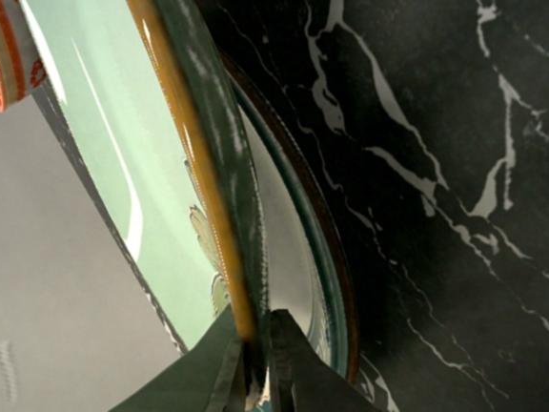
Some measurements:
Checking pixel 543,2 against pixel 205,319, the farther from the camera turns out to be pixel 205,319.
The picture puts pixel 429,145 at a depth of 16.1 centimetres.
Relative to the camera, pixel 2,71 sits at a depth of 31.9 centimetres.
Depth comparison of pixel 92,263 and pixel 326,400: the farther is pixel 92,263.
